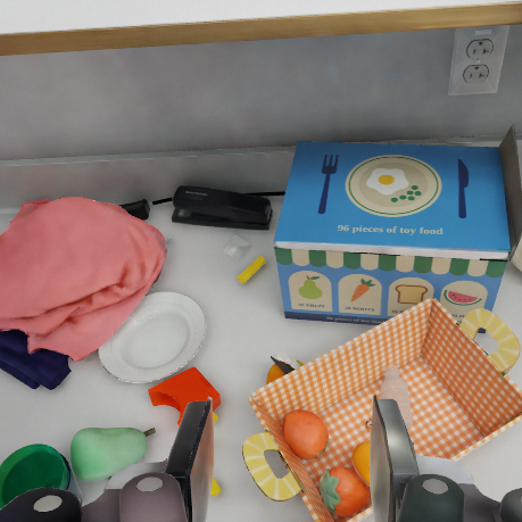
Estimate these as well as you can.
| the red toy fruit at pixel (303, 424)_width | 2.0 inches. |
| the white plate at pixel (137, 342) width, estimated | 6.0 inches. |
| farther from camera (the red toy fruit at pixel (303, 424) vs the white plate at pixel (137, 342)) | The white plate. |
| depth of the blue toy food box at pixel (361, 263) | 30.9 inches. |
